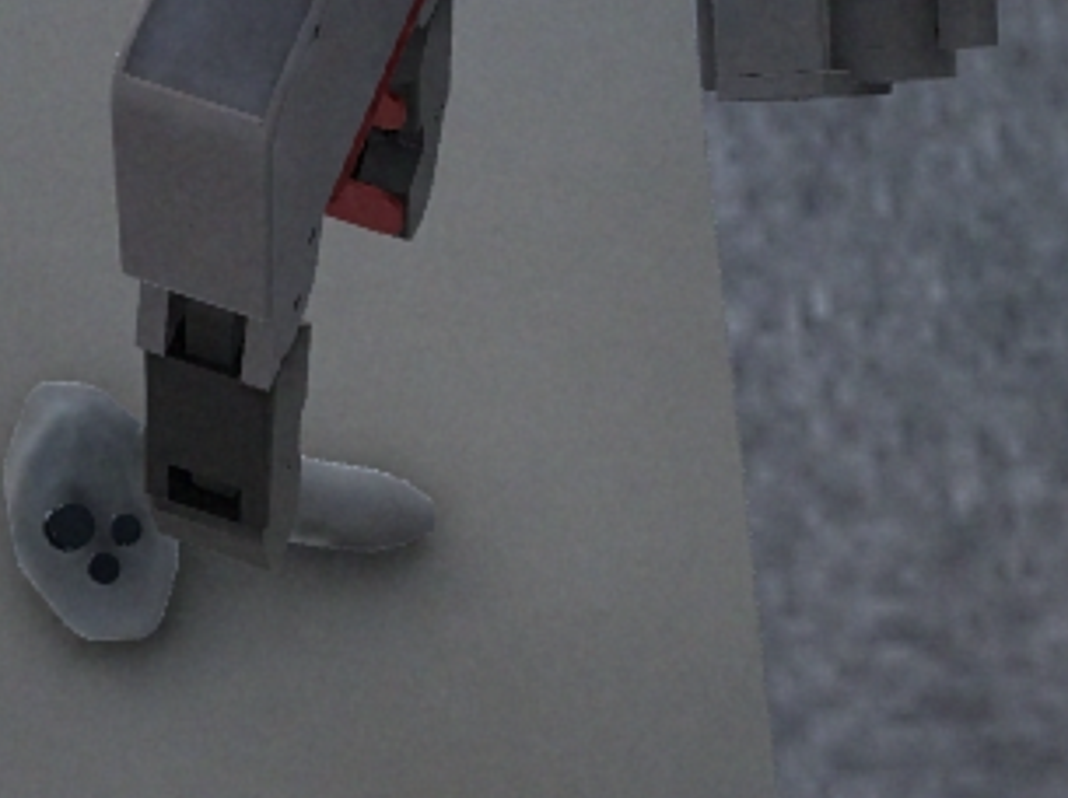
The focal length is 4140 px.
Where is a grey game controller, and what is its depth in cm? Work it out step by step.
Position in the image: (61, 446)
Edges: (46, 381), (124, 640)
Apparent size = sqrt((124 - 46)^2 + (640 - 381)^2) = 270 px
Physical size ≈ 9.4 cm
Depth = focal length * physical size / apparent size = 4140 * 9.4 / 270 = 144.1 cm
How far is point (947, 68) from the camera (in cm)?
116.9
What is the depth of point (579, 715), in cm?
142.0
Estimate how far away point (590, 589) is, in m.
1.441
